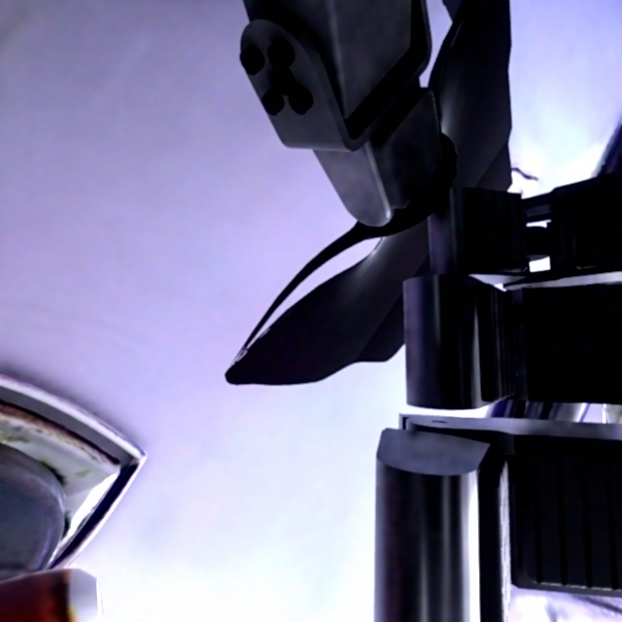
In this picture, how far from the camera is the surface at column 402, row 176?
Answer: approx. 3.0 inches
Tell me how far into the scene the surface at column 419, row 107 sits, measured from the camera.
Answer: approx. 2.9 inches
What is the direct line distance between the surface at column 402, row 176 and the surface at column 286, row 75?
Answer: approx. 1.2 inches
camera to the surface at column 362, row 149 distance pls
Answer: approx. 2.8 inches
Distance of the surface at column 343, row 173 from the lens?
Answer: approx. 3.2 inches
